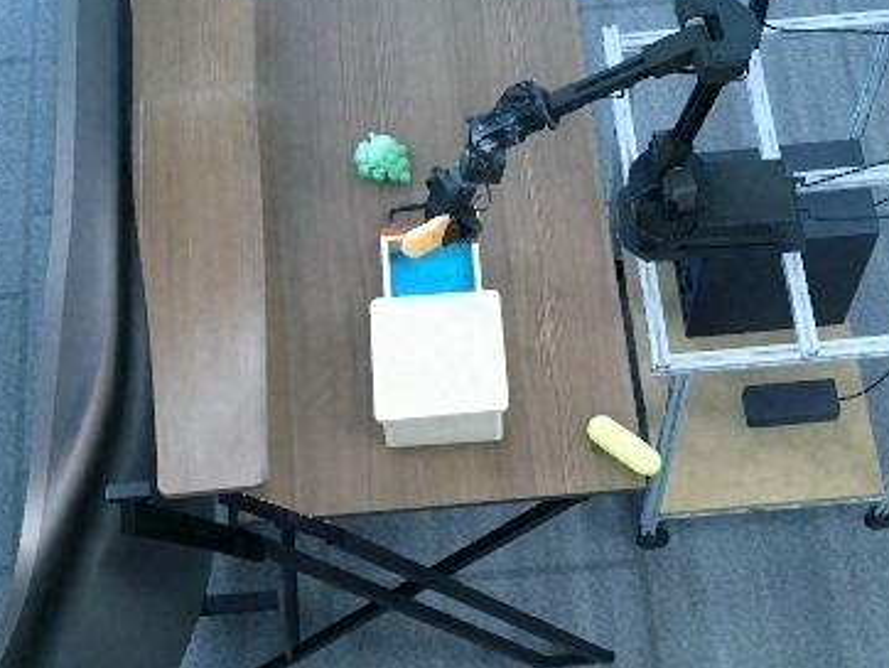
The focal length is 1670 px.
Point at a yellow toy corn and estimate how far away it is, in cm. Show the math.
Pixel: (625, 443)
Endpoints: (591, 422), (657, 469)
Apparent size = sqrt((657 - 591)^2 + (469 - 422)^2) = 81 px
Physical size ≈ 9.3 cm
Distance = focal length * physical size / apparent size = 1670 * 9.3 / 81 = 191.7 cm
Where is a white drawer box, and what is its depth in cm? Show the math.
Pixel: (455, 352)
Endpoints: (371, 326), (500, 321)
Apparent size = sqrt((500 - 371)^2 + (326 - 321)^2) = 129 px
Physical size ≈ 15.0 cm
Distance = focal length * physical size / apparent size = 1670 * 15.0 / 129 = 194.2 cm
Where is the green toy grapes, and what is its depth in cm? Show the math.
Pixel: (386, 160)
Endpoints: (354, 157), (404, 157)
Apparent size = 404 - 354 = 50 px
Physical size ≈ 6.4 cm
Distance = focal length * physical size / apparent size = 1670 * 6.4 / 50 = 213.8 cm
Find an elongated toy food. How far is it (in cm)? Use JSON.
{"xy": [413, 244], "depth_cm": 193.3}
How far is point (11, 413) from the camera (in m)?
2.816
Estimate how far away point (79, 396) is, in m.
1.868
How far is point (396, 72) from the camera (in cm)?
222.1
